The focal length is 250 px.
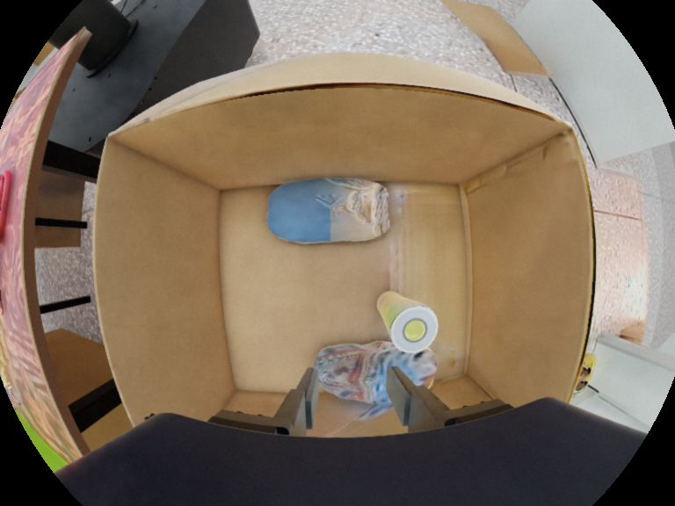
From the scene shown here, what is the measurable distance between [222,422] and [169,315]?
0.980 feet

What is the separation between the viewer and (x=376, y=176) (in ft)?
1.359

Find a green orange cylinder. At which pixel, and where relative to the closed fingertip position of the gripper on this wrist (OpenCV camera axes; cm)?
[408,330], offset (8.4, 1.9, 16.2)

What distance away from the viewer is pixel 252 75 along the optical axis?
21.4 centimetres

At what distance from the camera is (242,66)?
0.532m

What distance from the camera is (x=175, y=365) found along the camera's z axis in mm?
277

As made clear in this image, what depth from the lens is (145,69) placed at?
0.887 feet

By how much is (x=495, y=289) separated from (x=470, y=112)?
0.299 m

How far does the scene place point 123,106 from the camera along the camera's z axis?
0.272 meters

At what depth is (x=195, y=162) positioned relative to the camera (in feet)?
0.939

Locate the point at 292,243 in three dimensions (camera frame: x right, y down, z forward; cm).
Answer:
(-8.3, -1.7, 45.1)

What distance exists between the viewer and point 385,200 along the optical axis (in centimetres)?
41.4

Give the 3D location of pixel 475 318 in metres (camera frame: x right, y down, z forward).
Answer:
(0.271, 0.129, 0.425)

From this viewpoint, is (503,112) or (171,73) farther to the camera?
(171,73)

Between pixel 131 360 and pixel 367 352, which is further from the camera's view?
pixel 367 352

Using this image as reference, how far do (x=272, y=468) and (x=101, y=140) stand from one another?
1.803 feet

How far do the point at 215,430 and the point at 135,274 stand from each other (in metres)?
0.267
